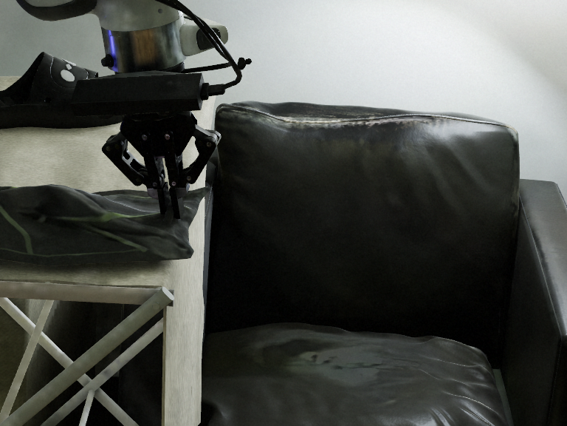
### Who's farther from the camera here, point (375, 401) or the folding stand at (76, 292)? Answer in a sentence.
Point (375, 401) is the farther one.

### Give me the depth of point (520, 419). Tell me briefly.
Approximately 2.59 meters.

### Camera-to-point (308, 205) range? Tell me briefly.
2.81 meters from the camera.

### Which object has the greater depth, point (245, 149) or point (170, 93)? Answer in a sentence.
I'd go with point (245, 149).

